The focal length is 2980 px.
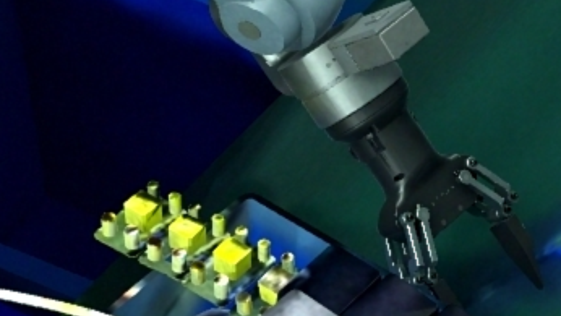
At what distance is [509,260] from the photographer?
2288 mm

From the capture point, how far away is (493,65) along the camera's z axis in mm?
2444

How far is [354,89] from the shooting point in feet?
7.08

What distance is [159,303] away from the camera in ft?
7.10

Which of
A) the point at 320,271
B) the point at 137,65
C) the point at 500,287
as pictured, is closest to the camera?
the point at 320,271

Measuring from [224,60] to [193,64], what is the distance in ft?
0.14

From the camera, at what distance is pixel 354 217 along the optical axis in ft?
7.64

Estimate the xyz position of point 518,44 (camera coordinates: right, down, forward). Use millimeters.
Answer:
(196, -94, 2460)

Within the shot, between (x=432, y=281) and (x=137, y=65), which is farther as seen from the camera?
(x=137, y=65)

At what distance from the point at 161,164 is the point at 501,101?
867 mm

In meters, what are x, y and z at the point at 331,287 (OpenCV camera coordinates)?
(0.036, 0.092, 2.111)

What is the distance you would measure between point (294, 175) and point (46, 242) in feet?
3.28

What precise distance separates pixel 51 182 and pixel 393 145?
122.7 centimetres

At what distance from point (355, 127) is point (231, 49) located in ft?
2.87

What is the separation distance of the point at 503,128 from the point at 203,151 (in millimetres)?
819

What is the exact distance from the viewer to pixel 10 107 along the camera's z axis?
323.5 cm

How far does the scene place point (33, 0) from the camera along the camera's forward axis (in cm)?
315.3

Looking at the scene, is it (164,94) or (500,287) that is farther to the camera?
(164,94)

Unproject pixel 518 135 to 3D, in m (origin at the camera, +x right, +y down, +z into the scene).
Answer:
(0.190, -0.018, 2.385)

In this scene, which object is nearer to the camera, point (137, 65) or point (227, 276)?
point (227, 276)

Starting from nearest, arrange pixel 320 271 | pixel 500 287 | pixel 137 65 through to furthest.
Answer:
pixel 320 271 → pixel 500 287 → pixel 137 65

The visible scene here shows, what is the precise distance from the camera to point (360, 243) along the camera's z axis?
2309 mm

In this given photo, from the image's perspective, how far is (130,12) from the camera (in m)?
3.08
